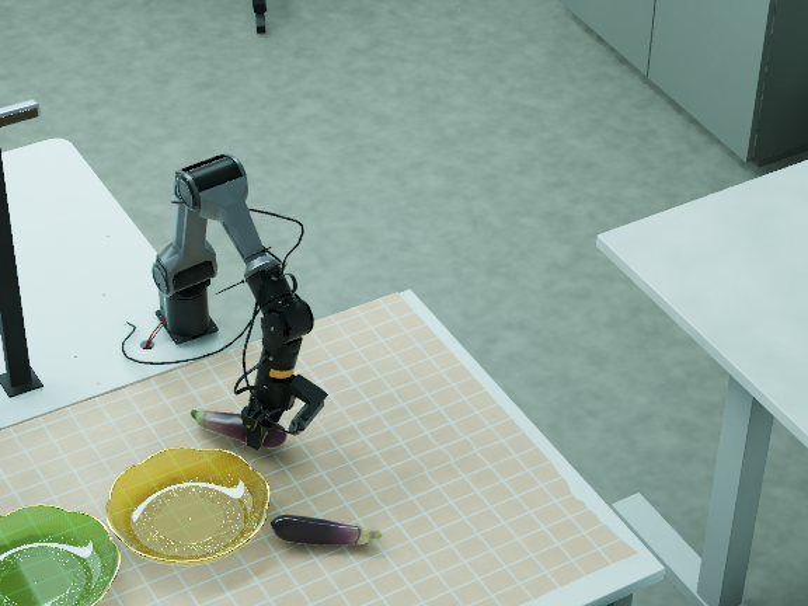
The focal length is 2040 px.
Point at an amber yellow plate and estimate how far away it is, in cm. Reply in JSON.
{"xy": [198, 495], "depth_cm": 318.7}
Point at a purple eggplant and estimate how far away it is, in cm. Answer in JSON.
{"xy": [225, 422], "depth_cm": 326.0}
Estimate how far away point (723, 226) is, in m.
3.847
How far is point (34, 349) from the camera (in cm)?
344.1
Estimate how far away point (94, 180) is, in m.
3.820
